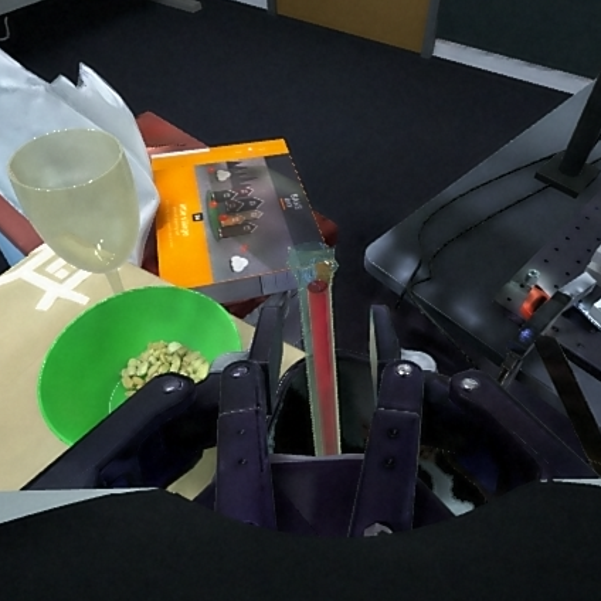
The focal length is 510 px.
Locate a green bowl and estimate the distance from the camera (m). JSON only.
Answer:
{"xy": [77, 369], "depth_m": 0.464}

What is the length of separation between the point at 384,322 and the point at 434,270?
38.1 cm

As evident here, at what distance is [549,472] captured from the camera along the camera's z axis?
115 mm

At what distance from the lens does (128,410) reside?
14.2 centimetres

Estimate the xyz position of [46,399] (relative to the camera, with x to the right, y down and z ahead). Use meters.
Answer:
(-0.194, 0.073, 0.420)

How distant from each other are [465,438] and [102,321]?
0.40m

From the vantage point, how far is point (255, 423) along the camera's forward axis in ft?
0.42

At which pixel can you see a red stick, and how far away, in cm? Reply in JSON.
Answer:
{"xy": [316, 332], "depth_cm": 29.0}

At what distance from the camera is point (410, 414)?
0.421 ft

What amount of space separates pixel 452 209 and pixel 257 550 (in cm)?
62.4

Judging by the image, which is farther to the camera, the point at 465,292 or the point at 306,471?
the point at 465,292

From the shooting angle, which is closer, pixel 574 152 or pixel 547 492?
pixel 547 492

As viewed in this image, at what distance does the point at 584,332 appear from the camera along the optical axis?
47.3 centimetres

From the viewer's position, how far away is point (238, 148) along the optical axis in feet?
3.18

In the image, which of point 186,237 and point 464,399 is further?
point 186,237

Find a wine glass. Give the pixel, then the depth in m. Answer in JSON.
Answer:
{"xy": [74, 189], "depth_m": 0.357}

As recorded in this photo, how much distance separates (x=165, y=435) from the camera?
0.15 metres

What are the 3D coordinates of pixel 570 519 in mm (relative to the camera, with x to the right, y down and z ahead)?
(8, 7, 16)

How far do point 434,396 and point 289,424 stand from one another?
0.20 m

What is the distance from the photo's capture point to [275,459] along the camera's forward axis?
128 millimetres
